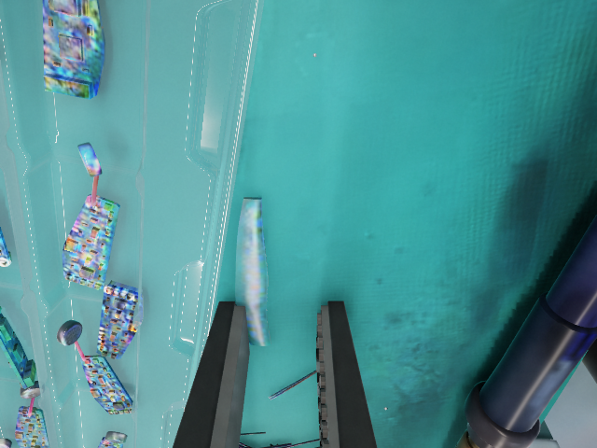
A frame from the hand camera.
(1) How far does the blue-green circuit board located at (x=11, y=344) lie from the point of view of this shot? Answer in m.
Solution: 0.124
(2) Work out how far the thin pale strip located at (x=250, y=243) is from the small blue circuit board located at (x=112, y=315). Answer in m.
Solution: 0.045
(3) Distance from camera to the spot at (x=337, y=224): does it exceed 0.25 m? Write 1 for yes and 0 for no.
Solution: 0
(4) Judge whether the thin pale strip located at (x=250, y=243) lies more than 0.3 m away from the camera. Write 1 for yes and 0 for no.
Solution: 0
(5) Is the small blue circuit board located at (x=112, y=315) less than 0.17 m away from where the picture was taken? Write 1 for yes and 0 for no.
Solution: 1
